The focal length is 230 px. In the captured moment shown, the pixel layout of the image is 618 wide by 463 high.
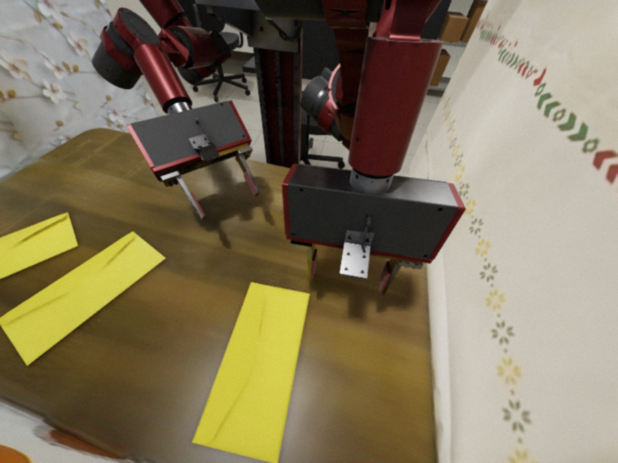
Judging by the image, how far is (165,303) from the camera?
15.36 inches

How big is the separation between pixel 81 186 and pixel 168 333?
46.6cm

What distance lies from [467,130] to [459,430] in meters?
0.486

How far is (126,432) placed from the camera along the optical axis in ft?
0.949

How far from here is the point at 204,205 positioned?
53.3 centimetres

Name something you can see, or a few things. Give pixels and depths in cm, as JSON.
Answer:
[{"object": "yellow envelope", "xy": [30, 327], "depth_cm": 35.2}]

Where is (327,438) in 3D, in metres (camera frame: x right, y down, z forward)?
(0.024, 0.269, 0.295)

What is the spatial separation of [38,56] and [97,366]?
789mm

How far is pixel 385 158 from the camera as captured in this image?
0.173 metres

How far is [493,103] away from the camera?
1.238 feet

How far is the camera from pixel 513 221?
29.8cm

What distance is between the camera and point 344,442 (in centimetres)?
29.3

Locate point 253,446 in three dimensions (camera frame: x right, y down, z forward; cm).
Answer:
(-7.0, 26.9, 28.3)

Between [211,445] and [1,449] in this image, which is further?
[211,445]

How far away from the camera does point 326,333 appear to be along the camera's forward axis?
1.225 feet

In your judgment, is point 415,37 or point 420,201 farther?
point 420,201

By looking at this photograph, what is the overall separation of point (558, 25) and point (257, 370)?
1.993ft

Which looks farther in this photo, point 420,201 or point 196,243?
point 196,243
